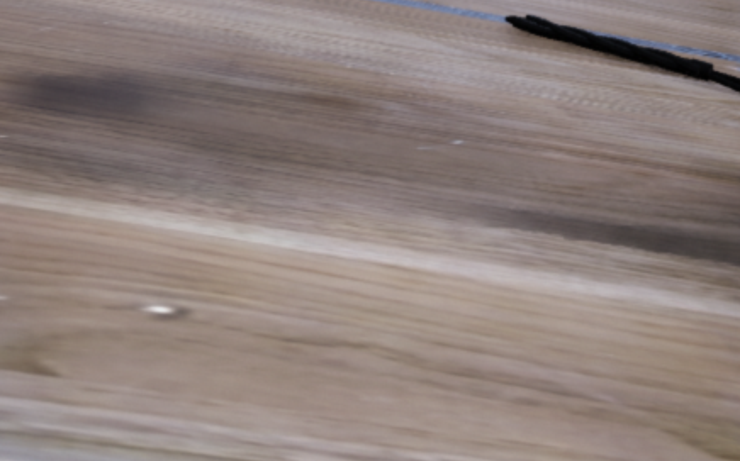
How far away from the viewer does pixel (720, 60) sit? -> I'd say 64.5 centimetres.
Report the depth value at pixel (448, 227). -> Maybe 32.8 centimetres.
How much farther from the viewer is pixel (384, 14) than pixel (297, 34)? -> Looks like 7.8 centimetres.
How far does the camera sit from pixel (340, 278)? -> Approximately 28.2 centimetres.
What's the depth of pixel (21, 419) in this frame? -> That's 20.3 centimetres.
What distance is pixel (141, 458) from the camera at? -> Its depth is about 19.8 centimetres.
